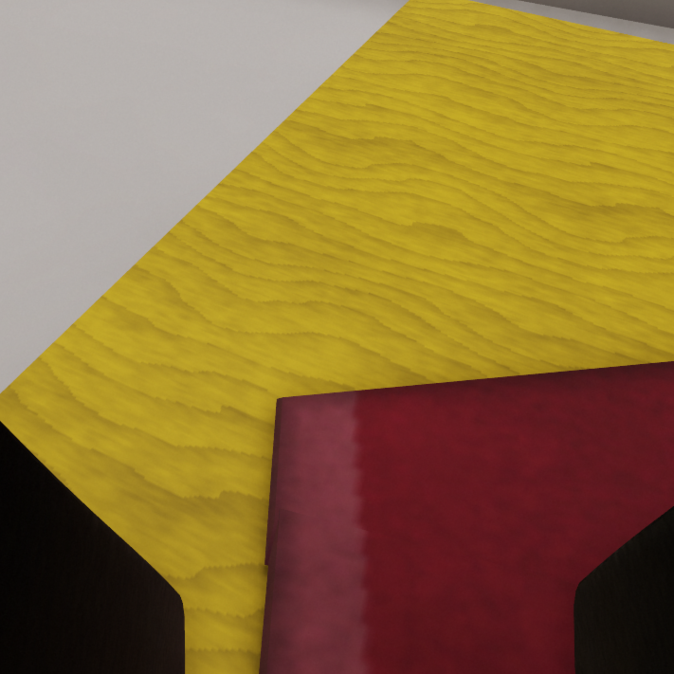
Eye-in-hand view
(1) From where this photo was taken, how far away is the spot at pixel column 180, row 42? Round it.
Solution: 0.40 metres
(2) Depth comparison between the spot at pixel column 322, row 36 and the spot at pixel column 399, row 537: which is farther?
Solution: the spot at pixel column 322, row 36
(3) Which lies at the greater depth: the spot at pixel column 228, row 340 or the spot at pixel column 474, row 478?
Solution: the spot at pixel column 228, row 340
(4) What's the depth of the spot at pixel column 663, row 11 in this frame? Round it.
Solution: 0.41 metres
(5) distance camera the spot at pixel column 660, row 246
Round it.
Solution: 0.16 metres
